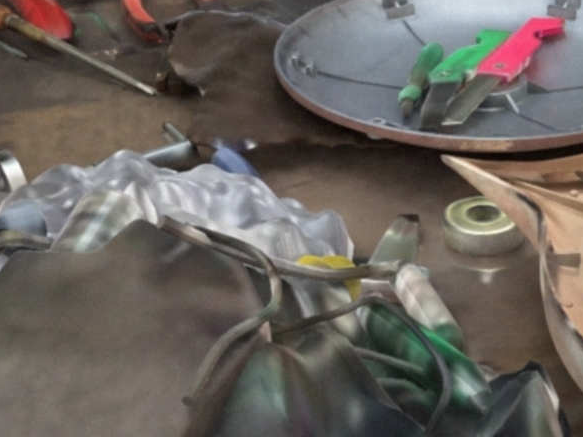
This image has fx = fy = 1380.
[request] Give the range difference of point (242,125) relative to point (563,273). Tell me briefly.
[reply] Looks like 185 millimeters.
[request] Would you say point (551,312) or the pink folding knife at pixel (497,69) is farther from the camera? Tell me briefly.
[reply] The pink folding knife at pixel (497,69) is more distant.
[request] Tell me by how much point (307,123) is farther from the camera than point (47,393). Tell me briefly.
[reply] 316 millimeters.
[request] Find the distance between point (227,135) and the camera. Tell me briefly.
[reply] It's 628 millimeters away.
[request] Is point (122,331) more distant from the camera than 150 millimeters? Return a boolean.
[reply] true
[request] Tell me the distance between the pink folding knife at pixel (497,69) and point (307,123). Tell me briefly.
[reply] Roughly 99 millimeters.
